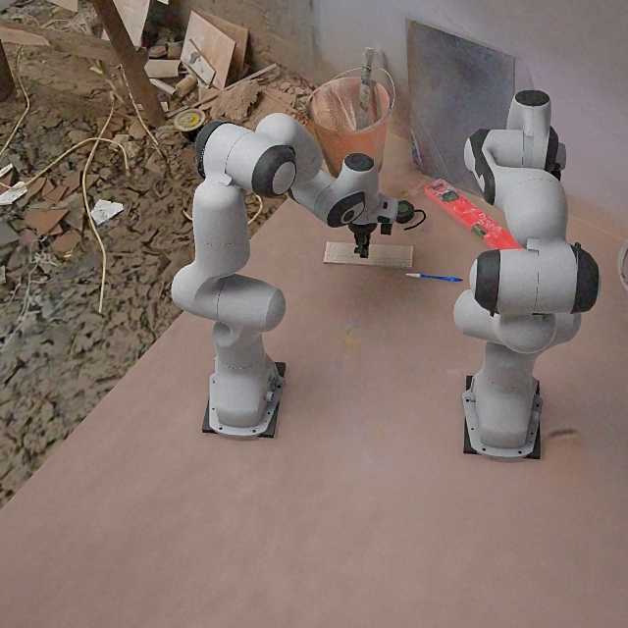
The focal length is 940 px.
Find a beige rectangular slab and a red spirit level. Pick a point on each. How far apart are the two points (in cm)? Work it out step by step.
Beige rectangular slab: at (381, 259), depth ≈ 248.5 cm
Red spirit level: at (446, 193), depth ≈ 259.1 cm
Offset in the image plane ≈ 26.7 cm
Depth offset = 259.1 − 248.5 = 10.6 cm
Straight-line distance = √(offset in the image plane² + depth offset²) = √(26.7² + 10.6²) = 28.7 cm
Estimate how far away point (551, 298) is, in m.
1.566
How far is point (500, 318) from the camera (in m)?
1.683
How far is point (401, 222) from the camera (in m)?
2.558
